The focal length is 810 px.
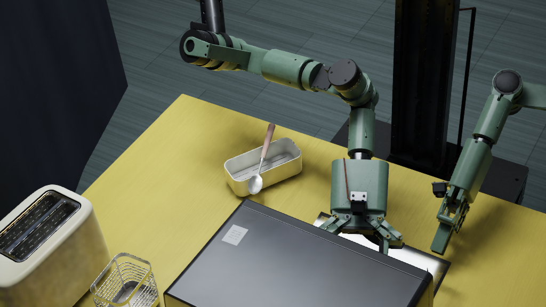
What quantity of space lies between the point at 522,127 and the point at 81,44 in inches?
60.78

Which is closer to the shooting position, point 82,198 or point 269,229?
point 269,229

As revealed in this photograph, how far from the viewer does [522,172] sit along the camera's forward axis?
2175 mm

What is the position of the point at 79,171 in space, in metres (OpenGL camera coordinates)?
(-0.667, -0.064, -2.805)

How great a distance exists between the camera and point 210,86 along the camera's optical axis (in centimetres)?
313.1

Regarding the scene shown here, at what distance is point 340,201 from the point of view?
1377 mm

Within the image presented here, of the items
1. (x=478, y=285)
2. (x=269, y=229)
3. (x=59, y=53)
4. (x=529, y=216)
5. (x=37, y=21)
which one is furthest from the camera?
(x=59, y=53)

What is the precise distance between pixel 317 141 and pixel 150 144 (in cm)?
36.8

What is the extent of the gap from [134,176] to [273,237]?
0.513 metres

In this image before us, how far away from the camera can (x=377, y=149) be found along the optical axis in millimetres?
2282

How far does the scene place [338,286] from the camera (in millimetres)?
1222

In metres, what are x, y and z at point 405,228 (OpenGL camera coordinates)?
(0.253, -0.144, -1.552)

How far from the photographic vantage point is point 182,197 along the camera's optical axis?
1658 millimetres

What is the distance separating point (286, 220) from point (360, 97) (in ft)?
0.888

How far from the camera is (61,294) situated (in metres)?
1.419

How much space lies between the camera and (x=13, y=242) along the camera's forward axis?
142.9 centimetres

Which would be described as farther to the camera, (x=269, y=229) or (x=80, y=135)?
(x=80, y=135)

